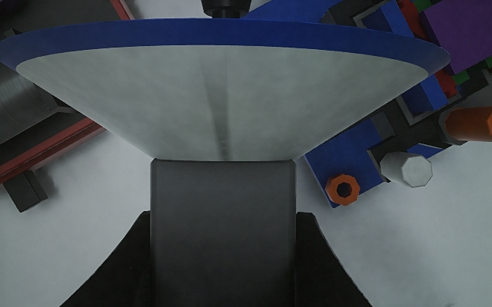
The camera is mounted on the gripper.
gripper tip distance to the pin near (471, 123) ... 121 mm.
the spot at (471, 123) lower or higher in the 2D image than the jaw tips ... Higher.
